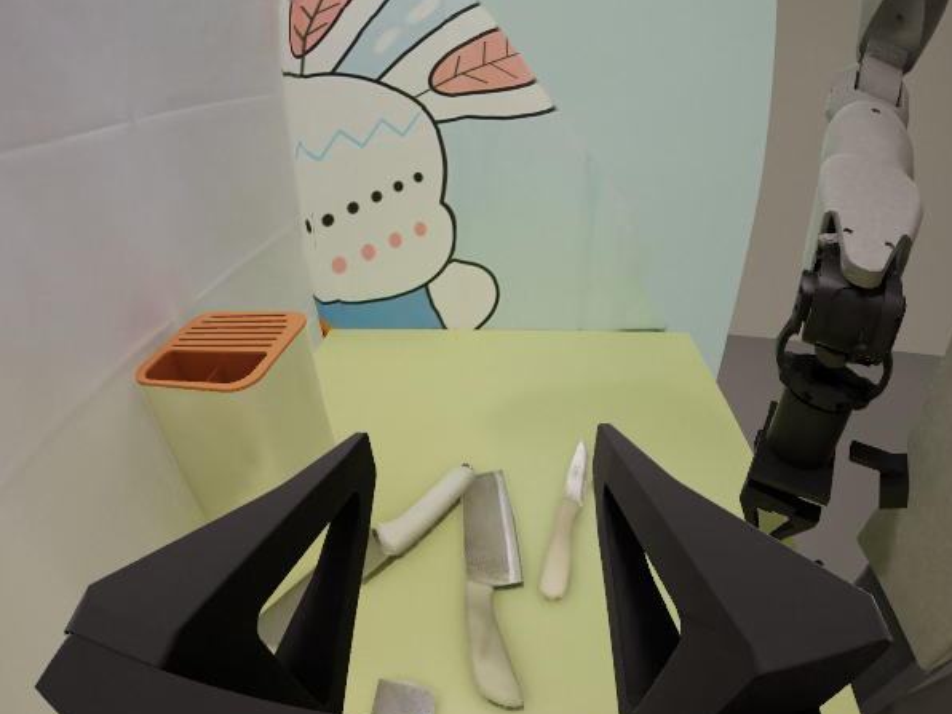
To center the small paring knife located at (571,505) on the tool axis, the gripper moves 0.068 m to the right and 0.303 m down.
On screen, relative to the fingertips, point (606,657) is lower.
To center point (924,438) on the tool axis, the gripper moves 0.350 m to the right and 0.138 m down.
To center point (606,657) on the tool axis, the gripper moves 0.085 m to the right and 0.315 m down.
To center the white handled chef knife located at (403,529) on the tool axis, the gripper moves 0.096 m to the left and 0.293 m down.
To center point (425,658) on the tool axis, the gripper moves 0.063 m to the left and 0.315 m down.
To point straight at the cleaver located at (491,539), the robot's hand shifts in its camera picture down.
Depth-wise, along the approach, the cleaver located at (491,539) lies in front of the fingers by 0.208 m.
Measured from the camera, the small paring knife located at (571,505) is 0.484 m away.
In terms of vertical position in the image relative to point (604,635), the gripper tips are further up.
